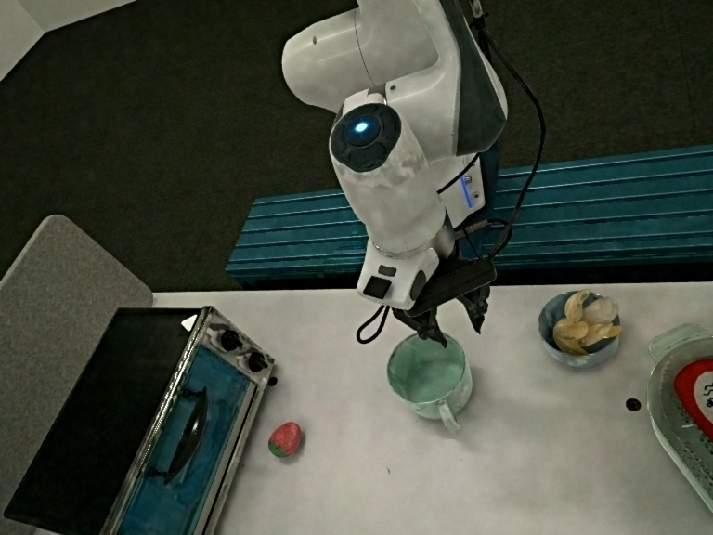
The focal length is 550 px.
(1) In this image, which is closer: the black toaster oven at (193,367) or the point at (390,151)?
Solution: point at (390,151)
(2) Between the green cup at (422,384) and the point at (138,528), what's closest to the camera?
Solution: point at (138,528)
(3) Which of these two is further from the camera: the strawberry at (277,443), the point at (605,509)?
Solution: strawberry at (277,443)
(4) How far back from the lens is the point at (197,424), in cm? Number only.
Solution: 79.2
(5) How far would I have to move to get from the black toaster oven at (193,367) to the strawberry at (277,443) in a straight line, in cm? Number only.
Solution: 18.7
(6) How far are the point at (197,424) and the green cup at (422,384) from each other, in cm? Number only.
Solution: 36.0
